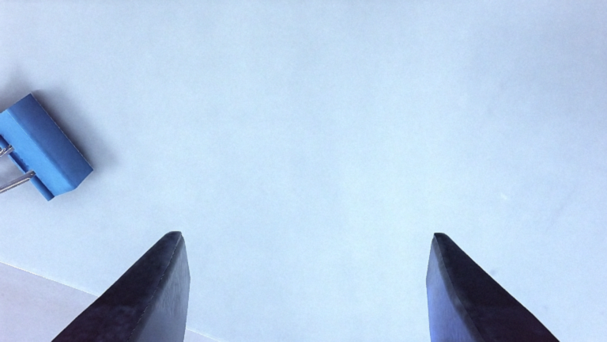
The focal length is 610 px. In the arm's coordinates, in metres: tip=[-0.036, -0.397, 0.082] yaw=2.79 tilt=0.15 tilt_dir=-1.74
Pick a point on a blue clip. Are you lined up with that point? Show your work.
Blue clip: at (52, 180)
Where the gripper would land: (309, 117)
Gap right in the picture ~ -0.069 m
Gap up in the picture ~ -0.016 m
Picture right, in the arm's axes = (cos(yaw), sin(yaw)) = (cos(2.79), sin(2.79)) = (-0.939, 0.344)
Picture up, in the arm's axes = (-sin(yaw), cos(yaw)) = (-0.344, -0.939)
Move = gap right * picture right + gap up * picture up = -0.069 * (-0.939, 0.344) + (-0.016) * (-0.344, -0.939) = (0.070, -0.009) m
Goal = tip + move = (-0.036, -0.397) + (0.070, -0.009) = (0.034, -0.406) m
Distance to move = sqrt(0.070**2 + (-0.009)**2) = 0.071 m
Lined up (within 0.02 m)? 0.071 >= 0.02, so no
